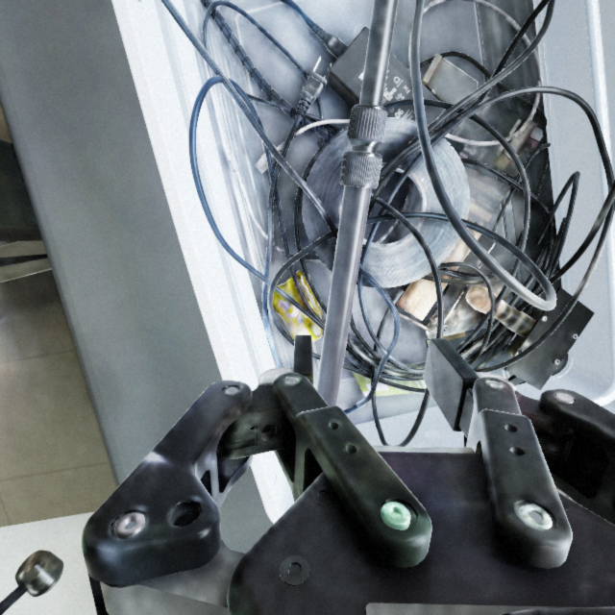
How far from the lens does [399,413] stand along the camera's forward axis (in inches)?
17.63

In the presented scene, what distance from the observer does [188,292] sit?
0.430m

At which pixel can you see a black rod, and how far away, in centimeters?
(357,161), 30.3 centimeters

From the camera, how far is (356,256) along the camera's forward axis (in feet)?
1.098

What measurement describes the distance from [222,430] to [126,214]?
381 millimetres

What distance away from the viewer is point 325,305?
1.424ft

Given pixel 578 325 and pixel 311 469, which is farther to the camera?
pixel 578 325

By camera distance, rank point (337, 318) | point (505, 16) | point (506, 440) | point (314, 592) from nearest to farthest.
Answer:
point (314, 592)
point (506, 440)
point (337, 318)
point (505, 16)

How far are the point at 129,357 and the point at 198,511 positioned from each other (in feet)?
1.345

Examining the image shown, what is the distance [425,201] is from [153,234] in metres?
0.289

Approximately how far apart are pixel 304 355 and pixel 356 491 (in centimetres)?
7.3

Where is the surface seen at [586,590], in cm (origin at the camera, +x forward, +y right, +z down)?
(6.2, 4.6, 4.7)

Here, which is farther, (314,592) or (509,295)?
(509,295)

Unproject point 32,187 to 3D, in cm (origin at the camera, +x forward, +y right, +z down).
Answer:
(40.0, -29.4, -12.8)

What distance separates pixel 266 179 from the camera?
1.336ft

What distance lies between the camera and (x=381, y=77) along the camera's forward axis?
0.948 ft

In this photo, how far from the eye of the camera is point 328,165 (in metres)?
0.356

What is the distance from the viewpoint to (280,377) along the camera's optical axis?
0.120m
